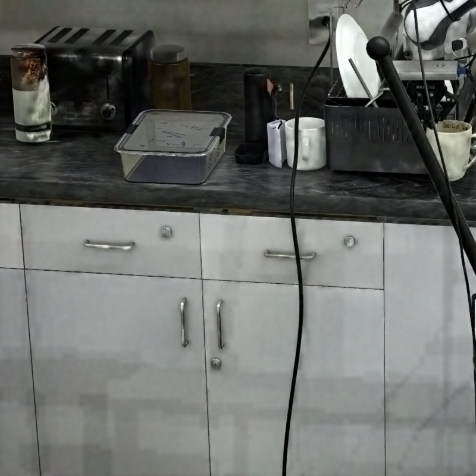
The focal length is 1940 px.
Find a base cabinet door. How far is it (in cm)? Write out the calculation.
Pixel: (128, 327)
Edge pixels: (33, 375), (206, 368)
Apparent size = √((206 - 33)² + (375 - 368)²) = 173 px
Real size ≈ 39.8 cm
Distance = focal length · real size / apparent size = 1940 · 39.8 / 173 = 446.3 cm
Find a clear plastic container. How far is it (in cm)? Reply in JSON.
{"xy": [152, 144], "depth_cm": 412.9}
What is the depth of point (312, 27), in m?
4.558
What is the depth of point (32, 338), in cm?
428.7
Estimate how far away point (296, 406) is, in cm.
423.9
